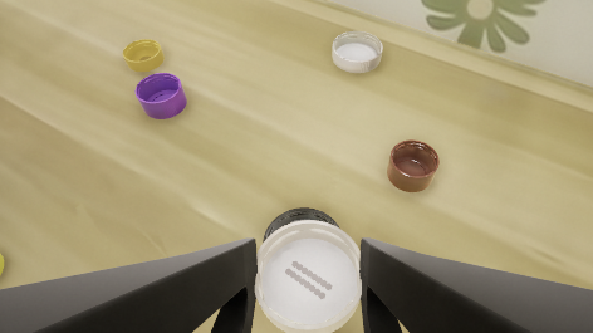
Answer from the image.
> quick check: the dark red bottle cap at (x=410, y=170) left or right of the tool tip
Right.
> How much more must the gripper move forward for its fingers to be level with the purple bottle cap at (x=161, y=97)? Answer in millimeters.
197 millimeters.
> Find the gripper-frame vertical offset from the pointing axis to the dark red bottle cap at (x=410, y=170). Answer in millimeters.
Down 16 millimeters.
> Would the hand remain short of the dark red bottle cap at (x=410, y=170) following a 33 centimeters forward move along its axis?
No.
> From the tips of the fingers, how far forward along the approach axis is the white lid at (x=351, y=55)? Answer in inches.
9.2 inches.
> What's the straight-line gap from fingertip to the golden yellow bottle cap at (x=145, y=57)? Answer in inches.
10.9 inches.
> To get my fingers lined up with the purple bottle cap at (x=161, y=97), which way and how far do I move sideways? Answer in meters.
Left 0.114 meters.
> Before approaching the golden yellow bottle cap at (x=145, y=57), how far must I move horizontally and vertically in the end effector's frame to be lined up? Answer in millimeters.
Left 139 millimeters, up 53 millimeters.
